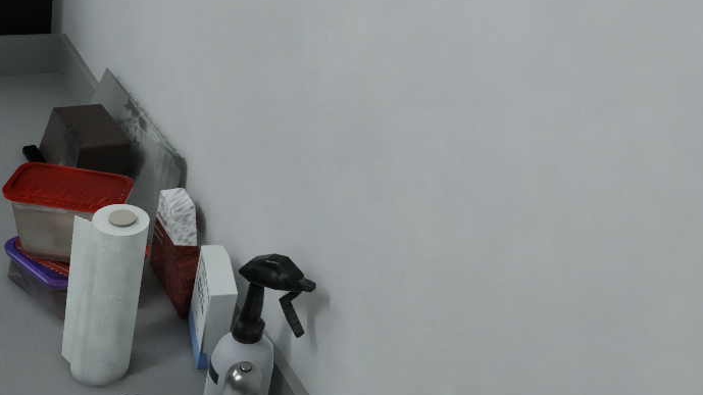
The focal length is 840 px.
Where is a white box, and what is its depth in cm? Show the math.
Position in the image: (218, 278)
Edge pixels: (201, 369), (223, 248)
Size in the image = sqrt((223 - 201)**2 + (369 - 248)**2) = 123 px
Actual size ~ 18.9 cm
Distance = focal length * actual size / size in the image = 840 * 18.9 / 123 = 129.1 cm
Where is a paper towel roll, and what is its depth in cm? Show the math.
Position in the image: (103, 283)
Edge pixels: (67, 289), (138, 298)
Size in the image = sqrt((138 - 67)**2 + (298 - 289)**2) = 72 px
Actual size ~ 9.9 cm
Distance = focal length * actual size / size in the image = 840 * 9.9 / 72 = 115.5 cm
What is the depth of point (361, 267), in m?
1.055
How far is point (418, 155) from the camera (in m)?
0.944
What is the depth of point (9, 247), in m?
1.362
